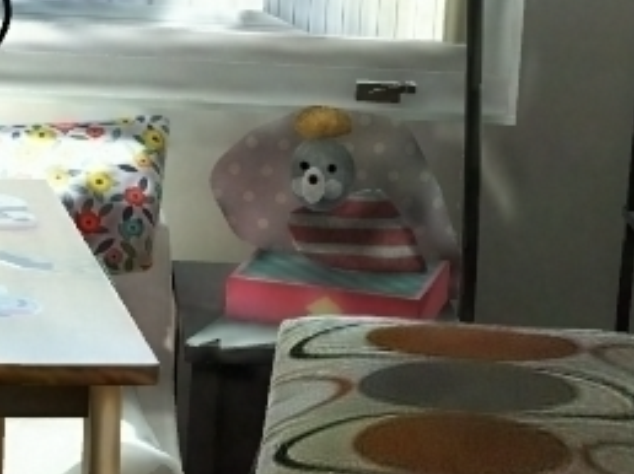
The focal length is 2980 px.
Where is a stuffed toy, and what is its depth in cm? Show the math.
Location: (350, 222)
Edge pixels: (290, 232), (370, 189)
Size in pixels = sqrt((370 - 290)**2 + (232 - 189)**2) = 91 px
Real size ~ 11.7 cm
Distance from the camera = focal length * real size / size in pixels = 2980 * 11.7 / 91 = 383.1 cm
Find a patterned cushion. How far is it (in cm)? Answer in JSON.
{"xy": [394, 433], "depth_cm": 338.1}
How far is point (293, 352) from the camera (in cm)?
351.4
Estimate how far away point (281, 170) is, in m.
3.908
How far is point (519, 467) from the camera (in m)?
3.350
